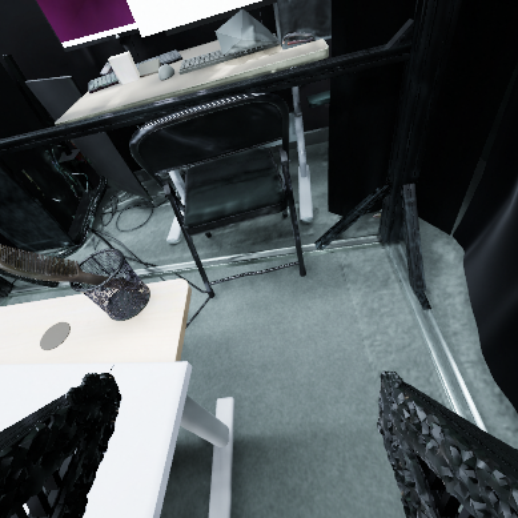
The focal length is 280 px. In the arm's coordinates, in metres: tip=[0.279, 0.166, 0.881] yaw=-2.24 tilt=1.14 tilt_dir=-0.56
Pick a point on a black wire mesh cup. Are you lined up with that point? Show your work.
Black wire mesh cup: pixel (119, 305)
Going straight down, the gripper lands at: (327, 498)
Error right in the image: about -0.283 m
Error up in the image: about 0.229 m
Image right, in the arm's axes = (cos(yaw), sin(yaw)) = (cos(-2.24), sin(-2.24)) = (-0.620, -0.784)
Image up, in the arm's axes = (-sin(yaw), cos(yaw)) = (0.784, -0.620)
Move = error right * image right + error up * image up = -0.283 * (-0.620, -0.784) + 0.229 * (0.784, -0.620) = (0.355, 0.080) m
New position = tip + move = (0.279, 0.166) + (0.355, 0.080) = (0.634, 0.246) m
Distance to move = sqrt(0.355^2 + 0.080^2) = 0.364 m
Lined up (within 0.02 m)? 0.364 >= 0.02, so no
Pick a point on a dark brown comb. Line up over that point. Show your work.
Dark brown comb: pixel (45, 272)
Going straight down, the gripper lands at: (327, 498)
Error right in the image: about -0.343 m
Error up in the image: about 0.234 m
Image right, in the arm's axes = (cos(yaw), sin(yaw)) = (cos(-2.24), sin(-2.24)) = (-0.620, -0.784)
Image up, in the arm's axes = (-sin(yaw), cos(yaw)) = (0.784, -0.620)
Move = error right * image right + error up * image up = -0.343 * (-0.620, -0.784) + 0.234 * (0.784, -0.620) = (0.396, 0.124) m
New position = tip + move = (0.279, 0.166) + (0.396, 0.124) = (0.675, 0.290) m
Distance to move = sqrt(0.396^2 + 0.124^2) = 0.415 m
Lined up before moving (within 0.02 m)? 0.415 >= 0.02, so no
